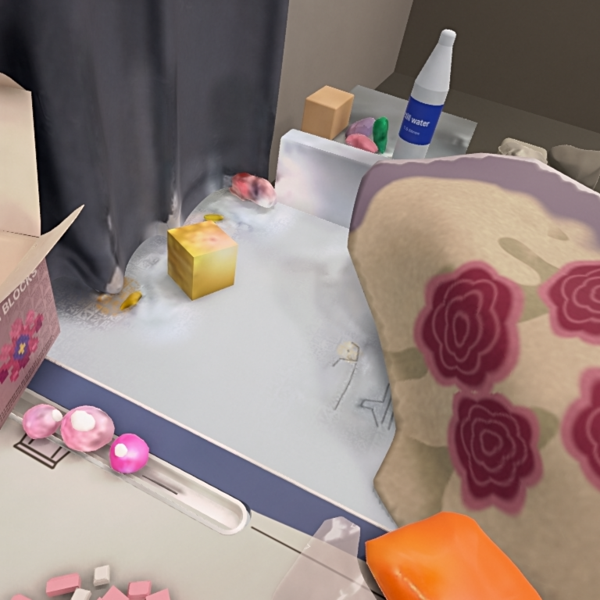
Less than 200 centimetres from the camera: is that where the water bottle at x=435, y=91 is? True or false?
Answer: true
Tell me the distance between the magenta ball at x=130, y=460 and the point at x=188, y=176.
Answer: 70.2 centimetres
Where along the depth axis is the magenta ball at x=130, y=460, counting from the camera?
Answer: 32.2 centimetres
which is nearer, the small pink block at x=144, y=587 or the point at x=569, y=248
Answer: the small pink block at x=144, y=587
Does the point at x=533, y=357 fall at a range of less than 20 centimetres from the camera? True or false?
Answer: false
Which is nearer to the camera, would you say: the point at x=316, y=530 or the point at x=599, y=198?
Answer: the point at x=316, y=530
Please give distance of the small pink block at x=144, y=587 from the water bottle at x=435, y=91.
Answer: 101.3 centimetres
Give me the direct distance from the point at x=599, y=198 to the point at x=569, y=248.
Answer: 22.6 centimetres
